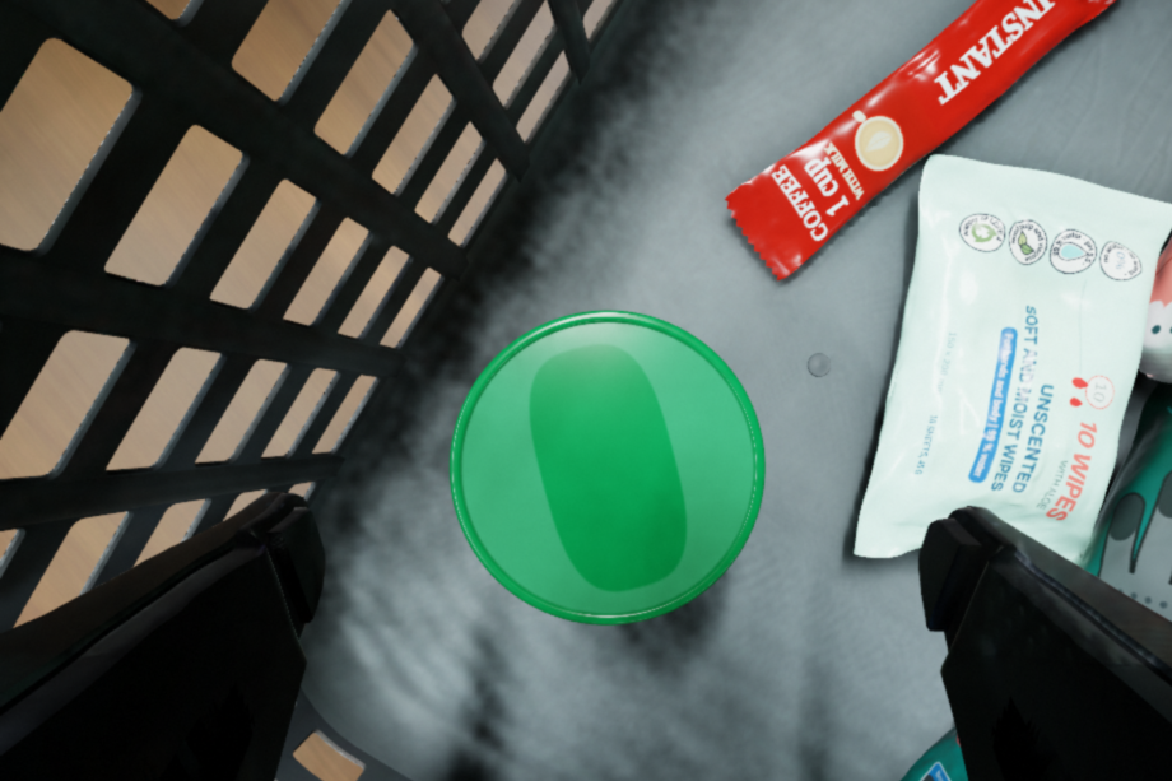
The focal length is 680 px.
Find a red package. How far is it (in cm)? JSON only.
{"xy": [950, 79], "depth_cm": 21.5}
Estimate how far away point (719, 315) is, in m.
0.23
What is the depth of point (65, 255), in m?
0.09
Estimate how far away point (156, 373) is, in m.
0.12
